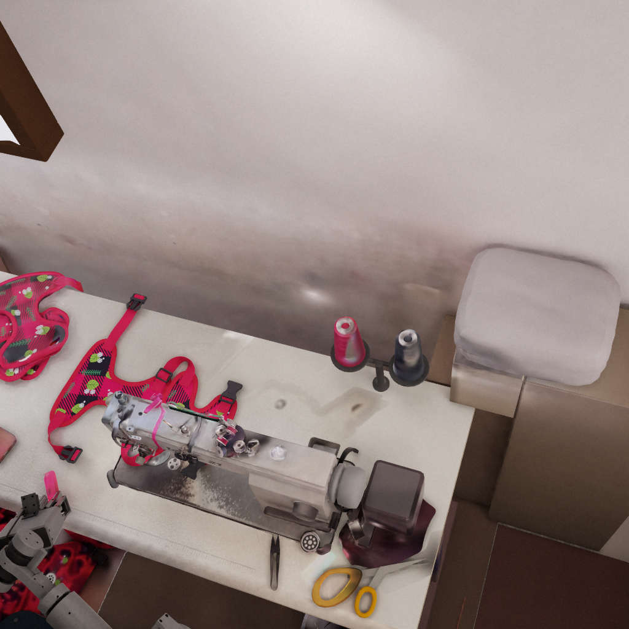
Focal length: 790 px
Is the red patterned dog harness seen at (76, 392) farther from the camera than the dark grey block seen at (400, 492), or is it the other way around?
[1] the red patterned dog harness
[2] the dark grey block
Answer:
1
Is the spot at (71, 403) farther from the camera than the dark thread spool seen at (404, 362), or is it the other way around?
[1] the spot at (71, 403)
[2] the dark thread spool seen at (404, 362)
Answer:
1
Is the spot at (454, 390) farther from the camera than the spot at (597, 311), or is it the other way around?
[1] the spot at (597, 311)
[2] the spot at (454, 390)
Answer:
2
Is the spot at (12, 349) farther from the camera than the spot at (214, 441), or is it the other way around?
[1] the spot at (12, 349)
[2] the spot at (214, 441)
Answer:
1
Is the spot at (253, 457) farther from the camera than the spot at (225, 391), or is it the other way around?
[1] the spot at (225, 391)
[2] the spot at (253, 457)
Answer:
1
